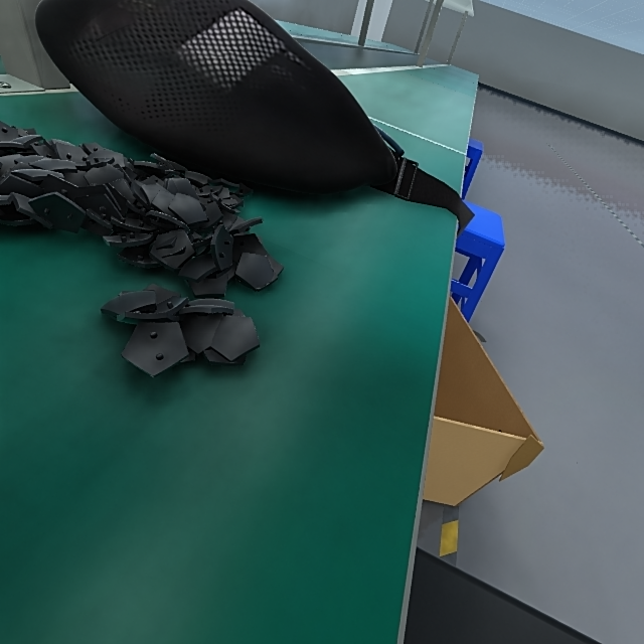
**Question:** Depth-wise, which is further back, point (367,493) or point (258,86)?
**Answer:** Point (258,86)

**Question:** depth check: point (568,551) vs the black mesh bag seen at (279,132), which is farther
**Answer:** Point (568,551)

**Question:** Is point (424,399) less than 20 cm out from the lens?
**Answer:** Yes

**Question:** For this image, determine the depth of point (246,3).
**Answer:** Roughly 23.2 cm

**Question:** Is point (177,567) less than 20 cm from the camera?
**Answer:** Yes

